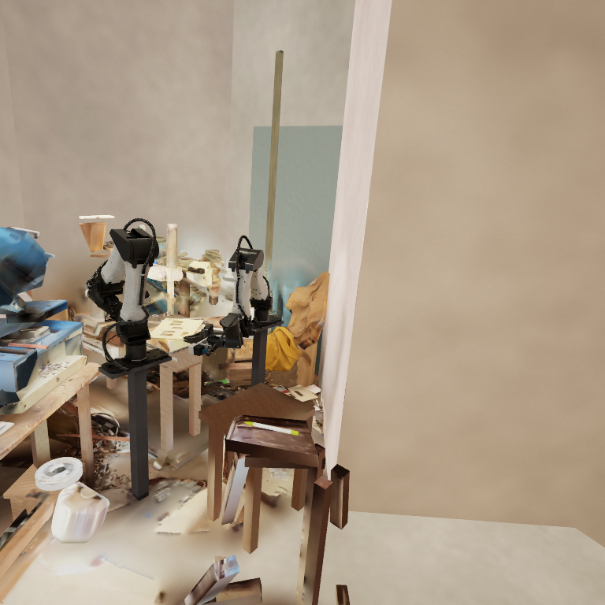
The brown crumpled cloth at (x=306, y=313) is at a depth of 2.2 m.
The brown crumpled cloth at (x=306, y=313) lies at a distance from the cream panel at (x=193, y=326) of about 0.8 m.
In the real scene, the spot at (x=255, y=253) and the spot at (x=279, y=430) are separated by 0.7 m, point to point.
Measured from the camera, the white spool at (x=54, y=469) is 1.4 m away.
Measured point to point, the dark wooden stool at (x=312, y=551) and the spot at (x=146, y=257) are 0.9 m apart.
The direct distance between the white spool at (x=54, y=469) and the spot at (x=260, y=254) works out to 1.0 m.
